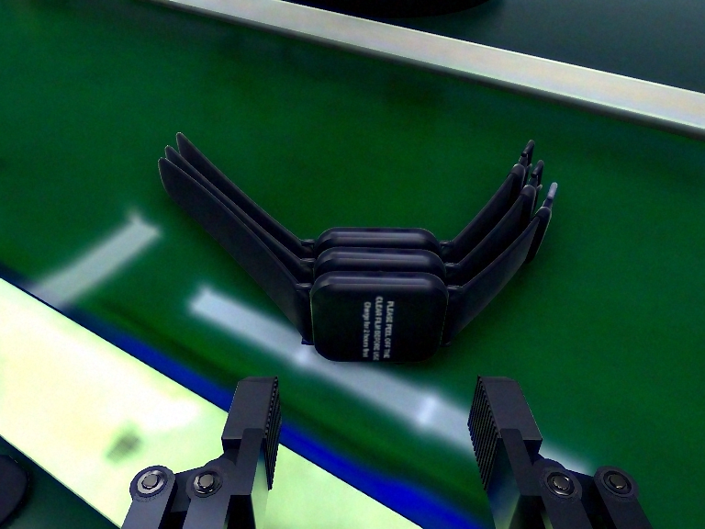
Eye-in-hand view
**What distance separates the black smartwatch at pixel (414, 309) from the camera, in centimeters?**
15 cm

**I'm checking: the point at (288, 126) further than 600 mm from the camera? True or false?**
False

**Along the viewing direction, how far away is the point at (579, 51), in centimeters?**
34 cm

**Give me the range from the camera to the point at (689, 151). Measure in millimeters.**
258 mm

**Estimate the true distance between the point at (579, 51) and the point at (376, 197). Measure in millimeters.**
217 mm

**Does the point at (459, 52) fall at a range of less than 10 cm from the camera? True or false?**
False

